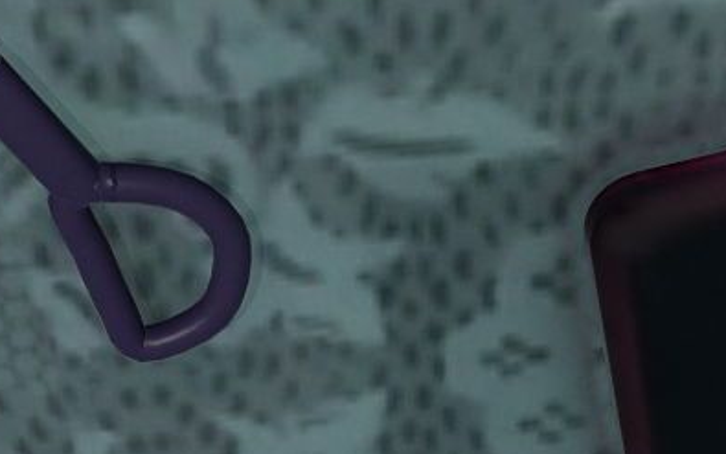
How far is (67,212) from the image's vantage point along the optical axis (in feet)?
0.715

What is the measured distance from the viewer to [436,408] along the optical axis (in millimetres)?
257

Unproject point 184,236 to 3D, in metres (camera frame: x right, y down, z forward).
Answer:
(-0.026, 0.001, 0.231)

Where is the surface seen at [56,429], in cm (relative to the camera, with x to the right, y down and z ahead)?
(-4.9, 3.2, 24.9)

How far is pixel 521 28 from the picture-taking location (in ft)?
0.714

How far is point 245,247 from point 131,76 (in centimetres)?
3.0

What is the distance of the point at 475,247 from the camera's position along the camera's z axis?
0.238m

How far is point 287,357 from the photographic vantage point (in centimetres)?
24.7

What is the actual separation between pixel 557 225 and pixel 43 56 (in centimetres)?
8.0

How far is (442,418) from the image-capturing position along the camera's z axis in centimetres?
25.8

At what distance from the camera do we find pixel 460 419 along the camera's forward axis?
25.9 cm

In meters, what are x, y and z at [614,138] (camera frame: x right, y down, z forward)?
(0.036, -0.013, 0.230)

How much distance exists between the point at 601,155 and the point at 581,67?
0.61 inches

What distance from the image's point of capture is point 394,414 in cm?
25.6

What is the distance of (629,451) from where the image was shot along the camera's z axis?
10.03 inches
